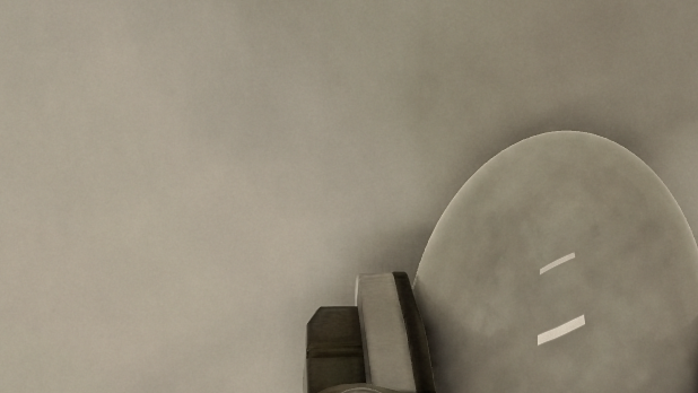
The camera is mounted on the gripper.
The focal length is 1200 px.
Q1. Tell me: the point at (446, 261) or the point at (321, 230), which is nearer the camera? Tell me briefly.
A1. The point at (446, 261) is closer to the camera.

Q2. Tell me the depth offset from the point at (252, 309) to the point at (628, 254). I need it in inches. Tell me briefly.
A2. My estimate is -1.8 in.

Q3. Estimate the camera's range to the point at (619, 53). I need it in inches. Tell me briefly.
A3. Its depth is about 6.9 in.

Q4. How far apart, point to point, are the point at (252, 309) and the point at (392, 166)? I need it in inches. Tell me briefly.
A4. About 1.2 in.

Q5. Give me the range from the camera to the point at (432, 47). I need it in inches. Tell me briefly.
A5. It's roughly 6.9 in from the lens.

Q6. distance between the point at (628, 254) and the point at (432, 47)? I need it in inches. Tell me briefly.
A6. Close to 1.9 in.

